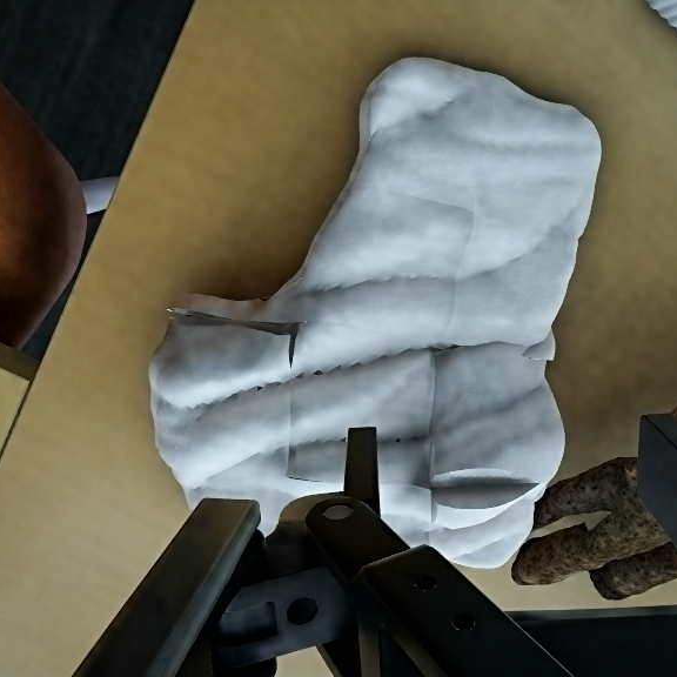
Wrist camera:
Q1. What's the along-axis gap between the gripper tips and the spot at pixel [352, 288]?
A1. 14.1 cm.

Q2. Does the direction the gripper faces take it within 2 cm of the spot at pixel [352, 288]? Write 1 for yes and 0 for no.
A2. 0

